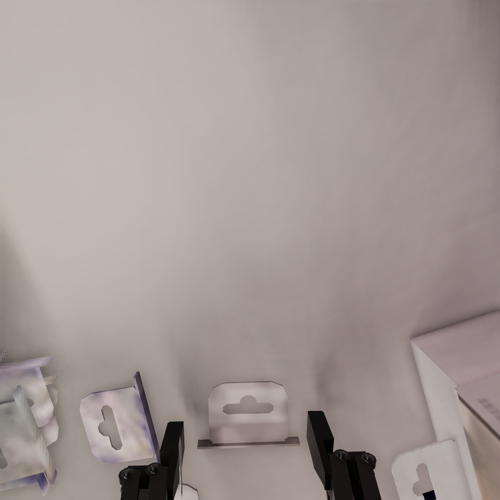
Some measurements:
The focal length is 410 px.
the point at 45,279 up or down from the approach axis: up
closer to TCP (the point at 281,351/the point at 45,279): point at 281,351
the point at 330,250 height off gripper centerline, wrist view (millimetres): 81 up
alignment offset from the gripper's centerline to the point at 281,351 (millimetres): 18 right; 30 up
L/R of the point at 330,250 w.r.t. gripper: right
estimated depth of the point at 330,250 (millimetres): 197
